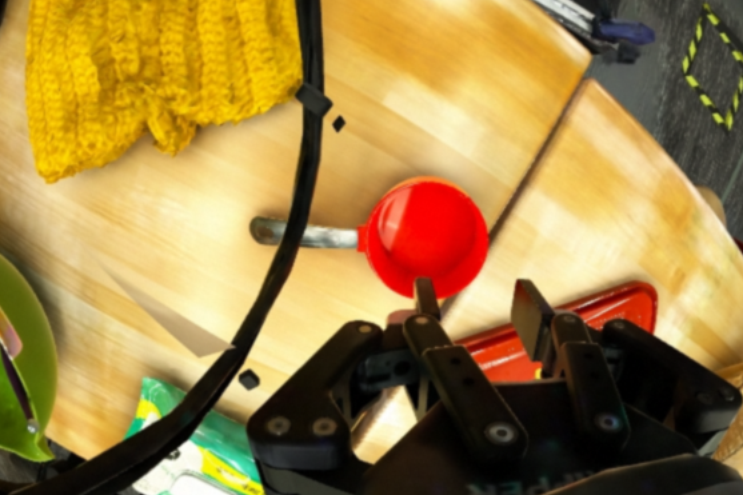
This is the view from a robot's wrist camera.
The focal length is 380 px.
Where do I need to move, side to side and up and down, to be pointing at the spot at column 730, row 307, in meters?
0.394 metres right and 0.105 metres down should do it.

How far ahead of the fingertips, along the gripper's axis, is the spot at column 600, row 306, in meters?
0.113 metres in the pointing direction.

How far forward, along the gripper's axis, is the spot at column 730, row 307 from the tips of the jaws, in meters?
Something like 0.164 metres.

I need to center on the spot at column 600, row 306. Shift left or right?
Confirmed: right.

From the wrist camera's point of view, how high or low is the spot at column 600, row 306 relative to the gripper's aim, in meters?
0.065 metres down in the tool frame.

